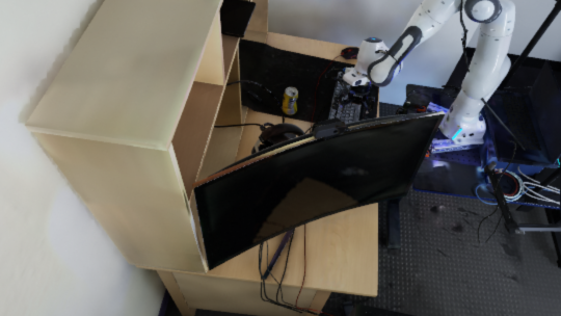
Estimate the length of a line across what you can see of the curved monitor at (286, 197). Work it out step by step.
Real size ≈ 74.3 cm
Edges: (204, 246), (433, 112)
Size in pixels = √((433 - 204)² + (246 - 112)²) = 265 px
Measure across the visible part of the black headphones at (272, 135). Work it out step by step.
Real size ≈ 15.2 cm
Edges: (255, 142), (298, 126)
Size in pixels = √((298 - 255)² + (142 - 126)²) = 46 px
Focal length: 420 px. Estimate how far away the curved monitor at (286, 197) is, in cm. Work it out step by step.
Depth = focal length × real size / size in pixels = 420 × 74.3 / 265 = 117.8 cm
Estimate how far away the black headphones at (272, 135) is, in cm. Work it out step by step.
Depth = focal length × real size / size in pixels = 420 × 15.2 / 46 = 138.8 cm
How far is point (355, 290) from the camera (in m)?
1.429
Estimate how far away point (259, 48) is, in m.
1.994
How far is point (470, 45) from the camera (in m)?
3.300
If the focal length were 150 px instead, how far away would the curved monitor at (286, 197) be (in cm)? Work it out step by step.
Depth = focal length × real size / size in pixels = 150 × 74.3 / 265 = 42.1 cm
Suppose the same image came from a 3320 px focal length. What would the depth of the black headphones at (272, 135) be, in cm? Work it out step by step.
Depth = focal length × real size / size in pixels = 3320 × 15.2 / 46 = 1097.0 cm
